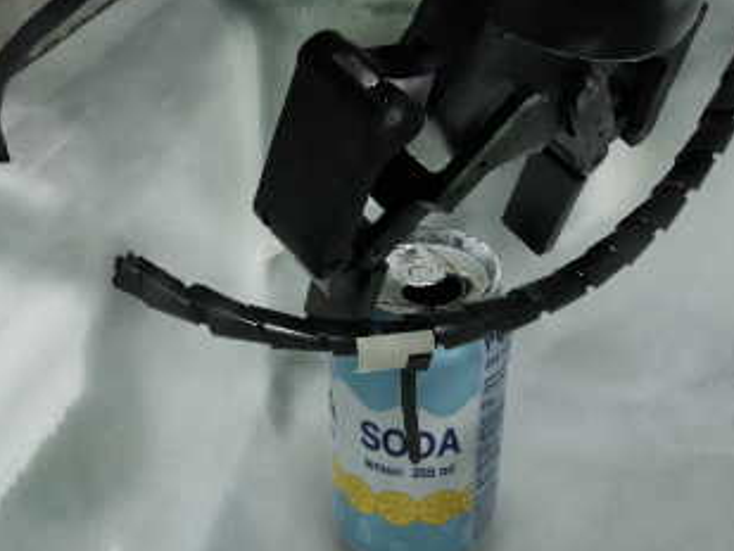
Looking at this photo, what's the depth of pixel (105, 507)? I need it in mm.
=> About 265 mm
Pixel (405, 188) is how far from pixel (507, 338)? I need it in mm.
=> About 90 mm
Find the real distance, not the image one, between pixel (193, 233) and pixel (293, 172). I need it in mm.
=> About 75 mm
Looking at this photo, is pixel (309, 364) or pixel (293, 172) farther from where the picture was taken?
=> Pixel (309, 364)
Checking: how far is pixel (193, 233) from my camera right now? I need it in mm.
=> About 316 mm
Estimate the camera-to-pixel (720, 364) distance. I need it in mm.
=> About 426 mm
